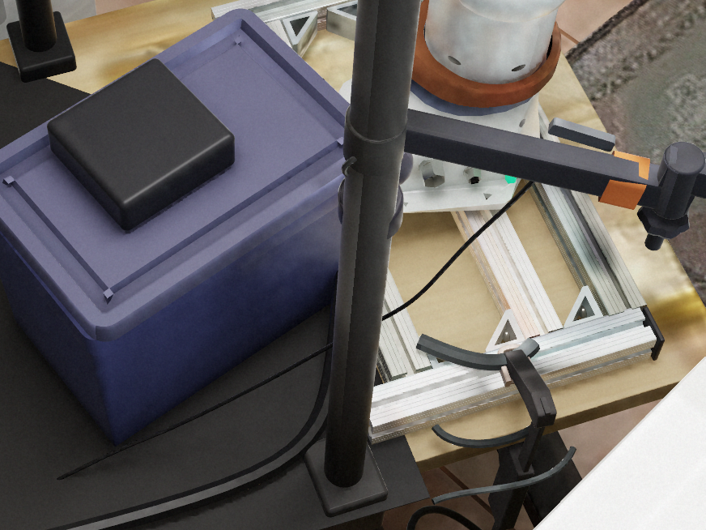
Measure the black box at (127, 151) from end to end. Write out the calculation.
Real size ~ 11.9 cm
Endpoints: (79, 182), (202, 103)
Size in pixels = sqrt((202 - 79)**2 + (182 - 103)**2) = 146 px
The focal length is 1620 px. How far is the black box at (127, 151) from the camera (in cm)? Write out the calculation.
Depth = focal length * real size / size in pixels = 1620 * 11.9 / 146 = 132.0 cm
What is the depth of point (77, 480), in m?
1.442
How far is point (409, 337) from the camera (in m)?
1.472
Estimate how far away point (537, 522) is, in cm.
201.9
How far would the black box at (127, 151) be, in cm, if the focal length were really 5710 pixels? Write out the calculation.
Depth = focal length * real size / size in pixels = 5710 * 11.9 / 146 = 465.4 cm
